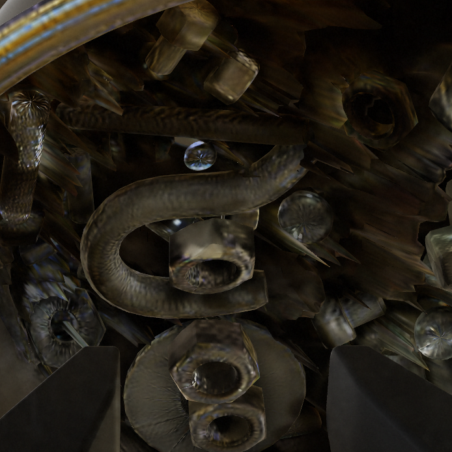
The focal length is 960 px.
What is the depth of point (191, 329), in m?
0.166
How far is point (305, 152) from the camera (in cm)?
14.7
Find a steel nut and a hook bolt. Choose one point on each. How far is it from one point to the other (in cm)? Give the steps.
Steel nut: at (211, 348), depth ≈ 16.2 cm
Hook bolt: at (208, 202), depth ≈ 15.1 cm
Difference across the image ≈ 2.5 cm
Depth difference = 16.2 - 15.1 = 1.1 cm
Straight-line distance = sqrt(difference across the image^2 + depth difference^2) = sqrt(2.5^2 + 1.1^2) = 2.7 cm
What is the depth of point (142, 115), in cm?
15.7
